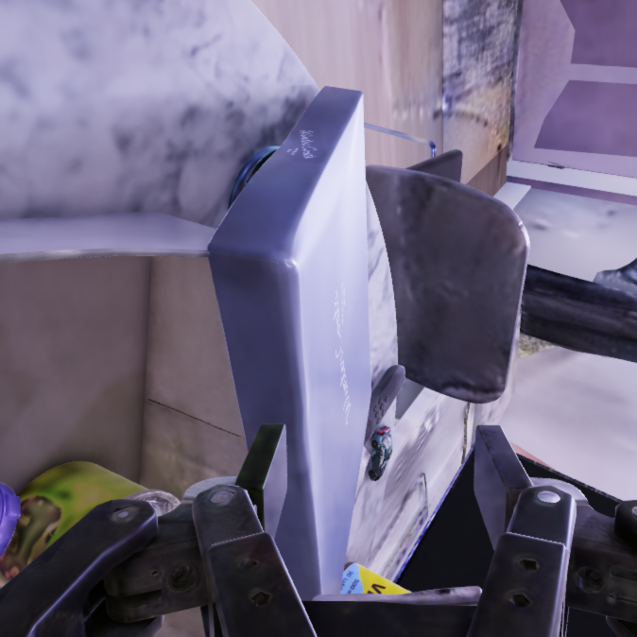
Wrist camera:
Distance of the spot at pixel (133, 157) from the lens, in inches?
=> Close to 13.3 inches.
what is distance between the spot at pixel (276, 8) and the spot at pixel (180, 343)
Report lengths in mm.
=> That's roughly 1320 millimeters.
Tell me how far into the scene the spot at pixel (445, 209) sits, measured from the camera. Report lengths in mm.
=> It's roughly 972 millimeters from the lens.
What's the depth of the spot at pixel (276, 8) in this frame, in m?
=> Looks like 1.434 meters.
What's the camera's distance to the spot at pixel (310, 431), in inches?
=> Maybe 11.9 inches.
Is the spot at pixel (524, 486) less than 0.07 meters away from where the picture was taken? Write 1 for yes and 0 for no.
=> 0
